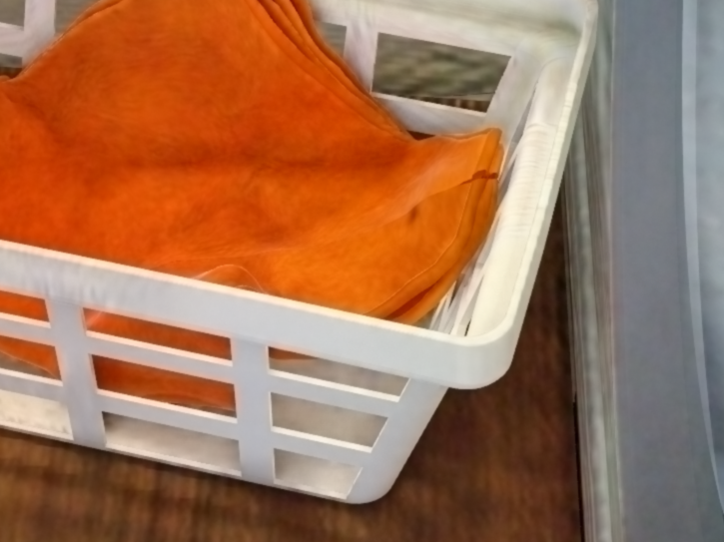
Would pixel <255, 128> be more than 20 cm from the camera in this shot?

Yep.

When you look at this picture and think about how far things are from the camera, which would you say is nearer, pixel <524, 304> or pixel <276, 234>?

pixel <524, 304>

How far is pixel <318, 471> from me, looking through this camera (cm)?

41

